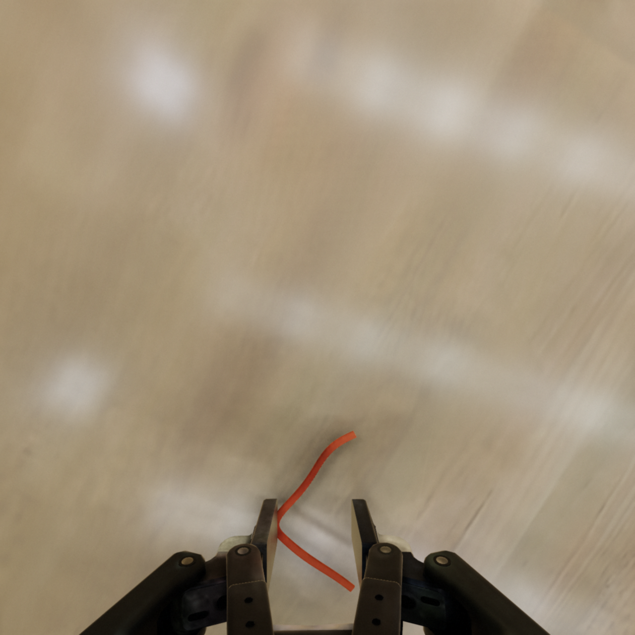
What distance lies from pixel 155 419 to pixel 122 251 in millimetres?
81

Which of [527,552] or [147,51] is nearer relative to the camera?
[147,51]

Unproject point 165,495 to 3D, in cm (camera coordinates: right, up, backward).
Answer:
(-7.5, -8.8, -20.3)

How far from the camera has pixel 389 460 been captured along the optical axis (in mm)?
203

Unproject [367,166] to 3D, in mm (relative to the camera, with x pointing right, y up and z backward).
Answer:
(23, 70, -191)

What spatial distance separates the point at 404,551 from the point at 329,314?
102 millimetres

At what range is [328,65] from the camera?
0.613 feet

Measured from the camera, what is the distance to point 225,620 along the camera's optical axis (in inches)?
5.47

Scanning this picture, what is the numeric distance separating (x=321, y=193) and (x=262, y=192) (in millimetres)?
27

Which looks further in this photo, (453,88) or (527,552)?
(527,552)

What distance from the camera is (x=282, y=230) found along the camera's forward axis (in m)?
0.19

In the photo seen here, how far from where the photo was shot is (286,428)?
0.659 ft

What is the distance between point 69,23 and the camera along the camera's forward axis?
7.20 inches

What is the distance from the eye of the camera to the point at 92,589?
0.21 meters

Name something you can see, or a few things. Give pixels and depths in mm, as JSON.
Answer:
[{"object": "small red string", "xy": [312, 561], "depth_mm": 190}]

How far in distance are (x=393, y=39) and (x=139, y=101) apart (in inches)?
4.65

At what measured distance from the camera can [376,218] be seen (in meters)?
0.19

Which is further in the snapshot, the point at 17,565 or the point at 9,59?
the point at 17,565
